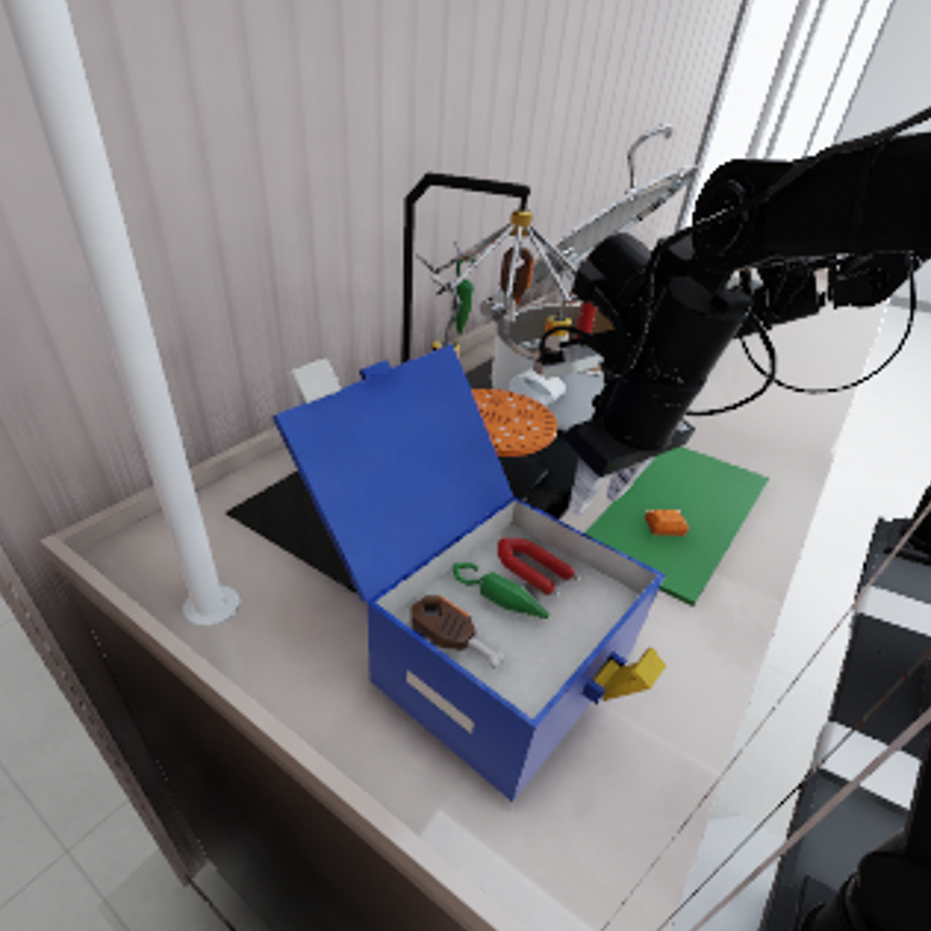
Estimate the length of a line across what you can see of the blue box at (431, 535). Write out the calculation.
Real span ≈ 34.7 cm
Edges: (292, 383), (588, 705)
Span in the image = √((588 − 292)² + (705 − 383)²) = 437 px
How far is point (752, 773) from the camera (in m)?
1.484
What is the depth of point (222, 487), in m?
0.769
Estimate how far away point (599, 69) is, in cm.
120.4
